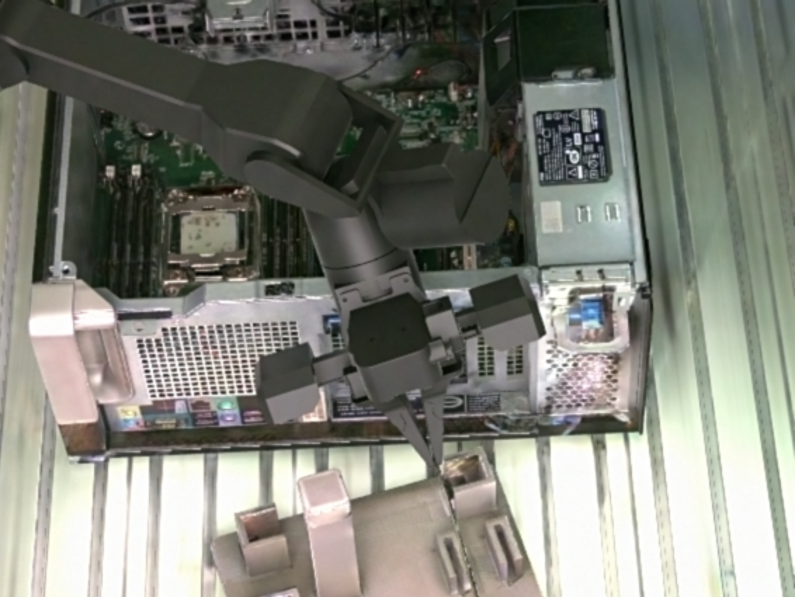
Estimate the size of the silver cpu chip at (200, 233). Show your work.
Actual span ~ 4.5 cm
Edge pixels: (179, 233), (238, 233)
Span in pixels = 238 - 179 = 59 px
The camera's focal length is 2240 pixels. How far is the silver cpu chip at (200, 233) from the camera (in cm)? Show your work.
Distance = focal length * actual span / span in pixels = 2240 * 4.5 / 59 = 170.8 cm
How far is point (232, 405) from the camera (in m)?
1.59
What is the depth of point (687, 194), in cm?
173.2
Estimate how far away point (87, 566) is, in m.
1.58
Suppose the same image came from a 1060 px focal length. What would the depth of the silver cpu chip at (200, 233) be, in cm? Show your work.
Distance = focal length * actual span / span in pixels = 1060 * 4.5 / 59 = 80.8 cm
